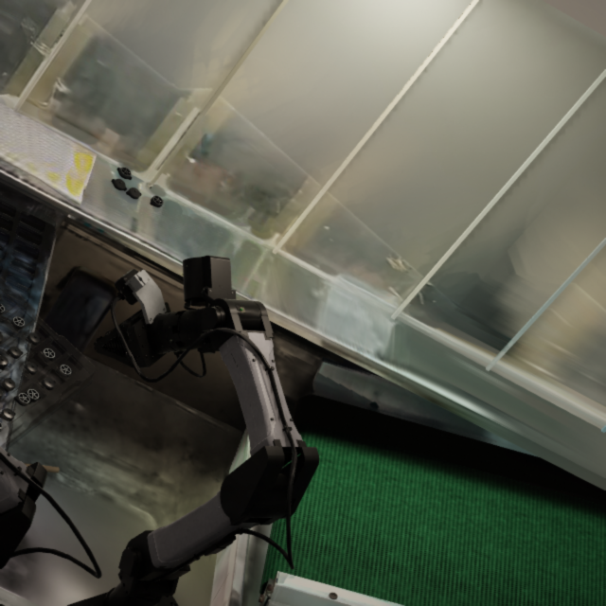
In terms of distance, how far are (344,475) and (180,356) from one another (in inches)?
20.03

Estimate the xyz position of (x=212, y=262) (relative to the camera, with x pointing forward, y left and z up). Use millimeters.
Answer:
(3441, 128, 57)

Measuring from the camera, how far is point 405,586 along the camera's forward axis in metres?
3.619

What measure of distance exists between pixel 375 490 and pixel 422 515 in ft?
0.272

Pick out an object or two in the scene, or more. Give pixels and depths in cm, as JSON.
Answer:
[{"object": "white paper sheet", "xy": [51, 158], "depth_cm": 357.6}, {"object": "plastic tray", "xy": [24, 382], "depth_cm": 340.2}]

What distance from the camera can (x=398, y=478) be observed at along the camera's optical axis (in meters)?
3.792

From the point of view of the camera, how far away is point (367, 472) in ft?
12.420

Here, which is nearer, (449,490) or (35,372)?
(35,372)

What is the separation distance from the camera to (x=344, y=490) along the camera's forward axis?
3.741m

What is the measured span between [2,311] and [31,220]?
0.256 m

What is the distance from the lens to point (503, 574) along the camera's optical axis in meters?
3.692

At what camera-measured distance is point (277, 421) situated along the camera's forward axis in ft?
10.881

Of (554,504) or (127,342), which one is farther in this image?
(554,504)

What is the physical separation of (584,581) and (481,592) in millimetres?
180

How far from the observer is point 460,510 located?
377.3 cm

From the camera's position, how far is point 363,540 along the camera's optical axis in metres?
3.670

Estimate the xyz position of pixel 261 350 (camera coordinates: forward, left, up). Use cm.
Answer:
(336.8, 5.7, -6.6)

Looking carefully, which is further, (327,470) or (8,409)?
(327,470)
